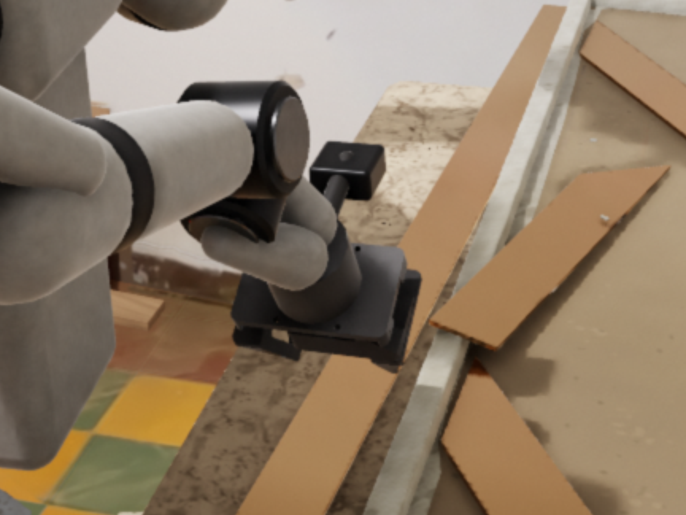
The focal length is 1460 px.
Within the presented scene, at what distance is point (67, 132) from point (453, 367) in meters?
0.538

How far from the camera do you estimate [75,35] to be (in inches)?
35.78

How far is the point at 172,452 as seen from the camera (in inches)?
99.60

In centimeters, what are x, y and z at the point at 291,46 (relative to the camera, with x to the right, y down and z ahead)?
(-9.3, -38.0, 262.9)

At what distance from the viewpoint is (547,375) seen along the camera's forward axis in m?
1.082

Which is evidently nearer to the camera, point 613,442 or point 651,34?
point 613,442

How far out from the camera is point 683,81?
1569mm

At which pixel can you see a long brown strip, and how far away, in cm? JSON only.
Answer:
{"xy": [324, 425], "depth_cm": 113.9}

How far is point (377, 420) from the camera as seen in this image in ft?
3.785

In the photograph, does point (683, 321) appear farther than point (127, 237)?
Yes

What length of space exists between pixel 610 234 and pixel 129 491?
1.366 meters

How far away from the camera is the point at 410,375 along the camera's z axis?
1207mm

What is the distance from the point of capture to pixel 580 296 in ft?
3.873

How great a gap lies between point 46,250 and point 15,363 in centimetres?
41.3

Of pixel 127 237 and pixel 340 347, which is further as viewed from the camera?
pixel 340 347

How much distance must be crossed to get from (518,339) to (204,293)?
1894 mm

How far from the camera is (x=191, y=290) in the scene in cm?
298.1

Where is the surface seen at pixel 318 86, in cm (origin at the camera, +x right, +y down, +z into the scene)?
(-4.5, -31.0, 264.7)

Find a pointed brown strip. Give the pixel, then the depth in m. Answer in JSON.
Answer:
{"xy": [493, 317], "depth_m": 1.113}
